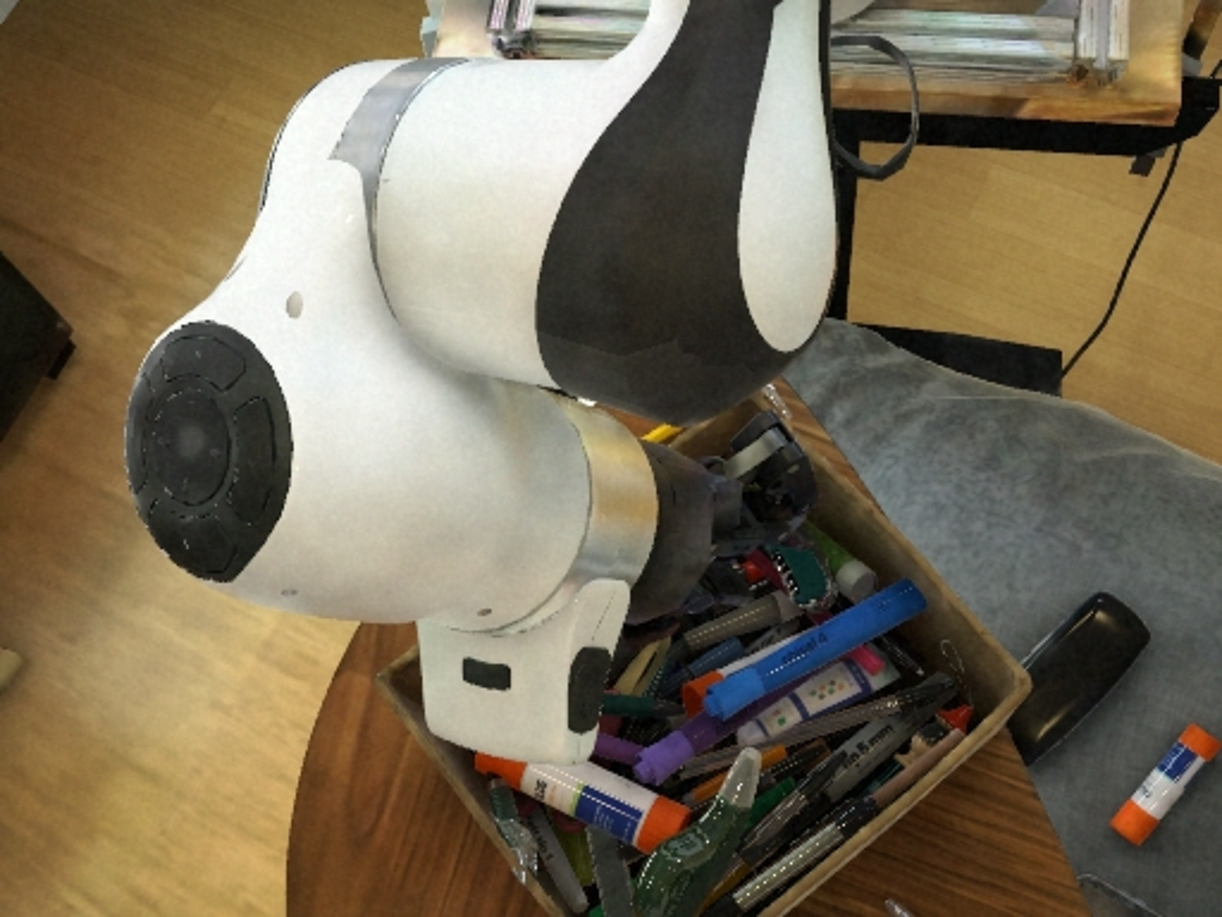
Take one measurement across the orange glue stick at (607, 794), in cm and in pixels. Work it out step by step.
Real size ≈ 2.7 cm
Opposite edges: (592, 825), (618, 773)
Apparent size = √((618 - 592)² + (825 - 773)²) = 58 px
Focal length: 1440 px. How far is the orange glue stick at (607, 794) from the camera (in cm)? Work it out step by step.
Depth = focal length · real size / apparent size = 1440 · 2.7 / 58 = 67.0 cm
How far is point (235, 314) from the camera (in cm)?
38.8
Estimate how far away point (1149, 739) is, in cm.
116.4
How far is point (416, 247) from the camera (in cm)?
40.1
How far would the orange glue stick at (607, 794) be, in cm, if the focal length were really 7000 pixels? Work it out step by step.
Depth = focal length · real size / apparent size = 7000 · 2.7 / 58 = 325.9 cm
